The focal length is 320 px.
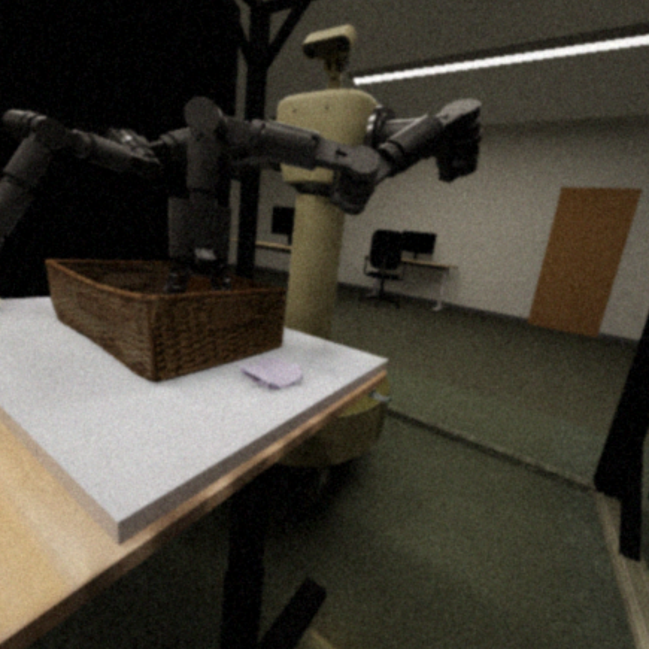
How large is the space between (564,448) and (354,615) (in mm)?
1341

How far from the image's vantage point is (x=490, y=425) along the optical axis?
1.647m

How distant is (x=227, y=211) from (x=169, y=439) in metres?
0.387

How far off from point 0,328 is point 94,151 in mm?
472

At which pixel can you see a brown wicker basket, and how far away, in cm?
(114,320), 50.2 cm

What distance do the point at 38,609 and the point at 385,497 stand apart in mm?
1068

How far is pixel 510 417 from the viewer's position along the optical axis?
5.790 feet

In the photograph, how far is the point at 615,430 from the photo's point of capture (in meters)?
1.123

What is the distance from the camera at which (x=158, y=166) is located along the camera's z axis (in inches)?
38.04

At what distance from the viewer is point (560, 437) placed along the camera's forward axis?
5.229ft

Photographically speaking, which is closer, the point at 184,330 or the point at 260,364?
the point at 184,330

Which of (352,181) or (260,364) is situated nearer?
(260,364)

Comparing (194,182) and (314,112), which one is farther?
(314,112)

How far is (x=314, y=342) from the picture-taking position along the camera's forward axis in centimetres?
71.9

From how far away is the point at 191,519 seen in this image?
29.7cm

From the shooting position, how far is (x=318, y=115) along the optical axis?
838 mm

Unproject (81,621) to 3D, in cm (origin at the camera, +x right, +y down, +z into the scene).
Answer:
(-50.2, 61.7, 72.6)

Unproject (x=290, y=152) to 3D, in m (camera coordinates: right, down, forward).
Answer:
(-0.058, -0.302, 0.556)

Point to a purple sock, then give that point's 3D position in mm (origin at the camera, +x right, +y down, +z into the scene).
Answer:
(276, 379), at (-70, 82, 489)
